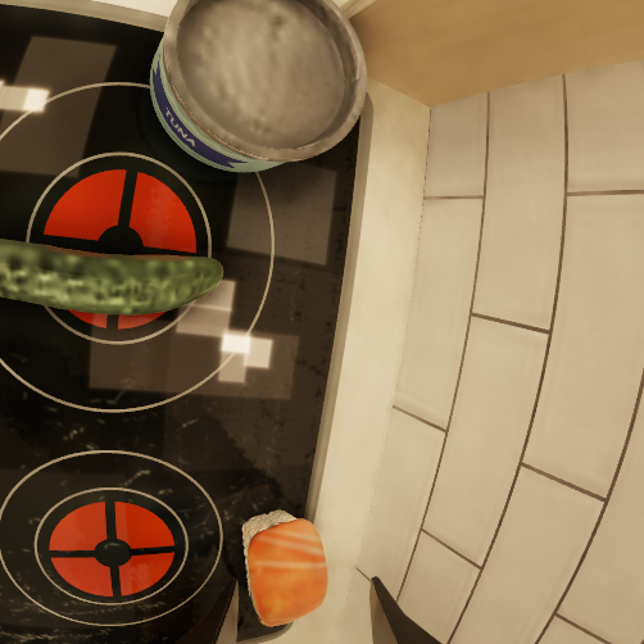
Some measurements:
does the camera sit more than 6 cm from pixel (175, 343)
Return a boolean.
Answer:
true
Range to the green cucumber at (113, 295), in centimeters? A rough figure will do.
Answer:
10
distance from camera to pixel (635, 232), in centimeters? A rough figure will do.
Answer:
11
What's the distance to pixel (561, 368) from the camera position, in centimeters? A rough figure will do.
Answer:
13
